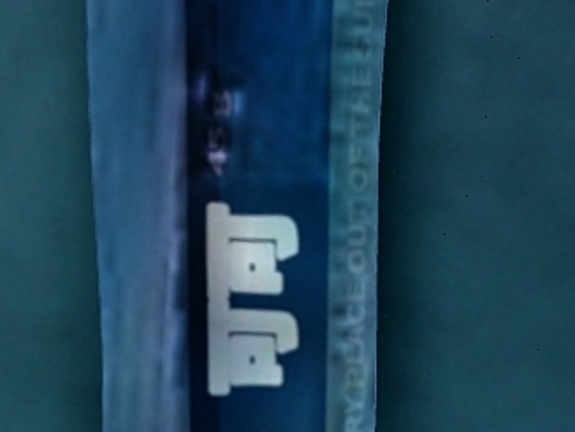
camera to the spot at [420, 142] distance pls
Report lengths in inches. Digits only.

8.9

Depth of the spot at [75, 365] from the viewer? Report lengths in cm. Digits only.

23.4

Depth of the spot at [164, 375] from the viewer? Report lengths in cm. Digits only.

21.0

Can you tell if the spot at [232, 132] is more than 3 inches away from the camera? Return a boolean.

True

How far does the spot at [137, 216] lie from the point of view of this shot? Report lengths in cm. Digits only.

20.5

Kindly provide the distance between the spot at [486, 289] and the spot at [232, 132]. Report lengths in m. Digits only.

0.062

